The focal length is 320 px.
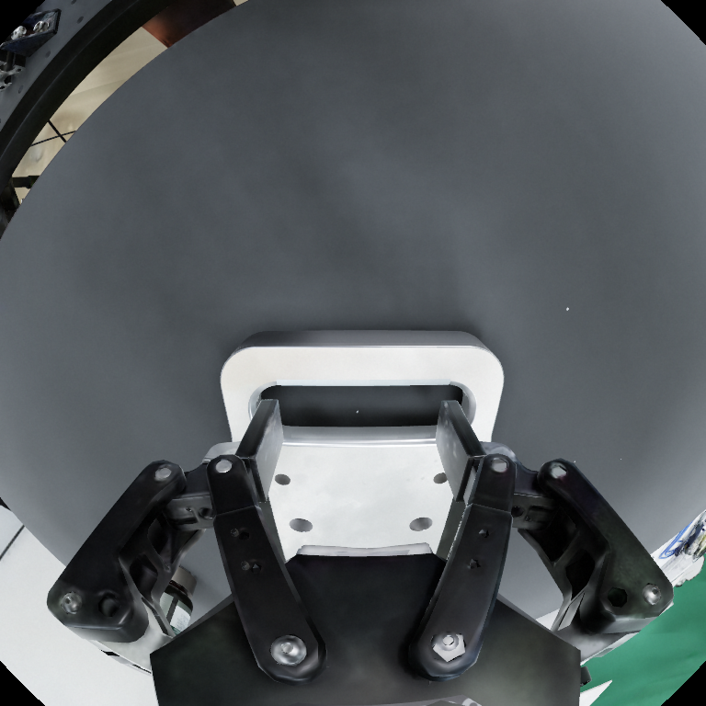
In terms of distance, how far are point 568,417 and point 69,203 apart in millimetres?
316

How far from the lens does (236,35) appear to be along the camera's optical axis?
0.292 feet

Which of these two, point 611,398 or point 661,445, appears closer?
point 611,398

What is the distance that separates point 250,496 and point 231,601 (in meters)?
0.028

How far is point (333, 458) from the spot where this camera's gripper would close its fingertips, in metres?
0.029

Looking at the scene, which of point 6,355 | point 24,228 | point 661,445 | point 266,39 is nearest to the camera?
point 266,39

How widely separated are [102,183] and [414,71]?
0.518ft

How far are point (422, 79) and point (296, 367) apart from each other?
136mm

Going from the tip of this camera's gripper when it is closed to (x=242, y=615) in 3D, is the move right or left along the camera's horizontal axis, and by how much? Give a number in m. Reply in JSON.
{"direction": "left", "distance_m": 0.022}

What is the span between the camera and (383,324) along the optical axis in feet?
0.468

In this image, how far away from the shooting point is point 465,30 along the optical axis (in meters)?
0.088

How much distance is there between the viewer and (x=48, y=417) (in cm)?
16.9

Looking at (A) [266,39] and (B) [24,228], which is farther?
(B) [24,228]

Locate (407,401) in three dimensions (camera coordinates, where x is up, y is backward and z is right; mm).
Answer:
(-24, -158, 27)

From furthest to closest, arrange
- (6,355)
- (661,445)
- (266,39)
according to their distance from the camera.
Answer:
(661,445) → (6,355) → (266,39)

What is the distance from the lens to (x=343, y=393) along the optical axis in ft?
0.512

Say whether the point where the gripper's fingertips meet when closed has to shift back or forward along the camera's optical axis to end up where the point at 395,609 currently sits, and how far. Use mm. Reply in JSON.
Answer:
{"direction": "back", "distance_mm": 88}

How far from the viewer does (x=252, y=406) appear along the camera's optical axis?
0.449 feet

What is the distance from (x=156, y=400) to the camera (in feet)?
0.522

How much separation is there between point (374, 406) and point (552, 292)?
4.18 inches

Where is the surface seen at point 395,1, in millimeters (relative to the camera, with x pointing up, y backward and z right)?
(160, -83, 19)

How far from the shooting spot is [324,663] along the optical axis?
0.034 m

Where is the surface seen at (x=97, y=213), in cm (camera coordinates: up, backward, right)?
(7.2, -11.9, -13.2)

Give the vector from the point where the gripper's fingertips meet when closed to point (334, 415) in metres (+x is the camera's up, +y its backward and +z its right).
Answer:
(-0.006, -0.026, -0.012)

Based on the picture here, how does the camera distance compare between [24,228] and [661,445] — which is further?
[661,445]

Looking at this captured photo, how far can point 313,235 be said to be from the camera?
5.04 inches

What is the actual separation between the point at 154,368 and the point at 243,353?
6.7cm
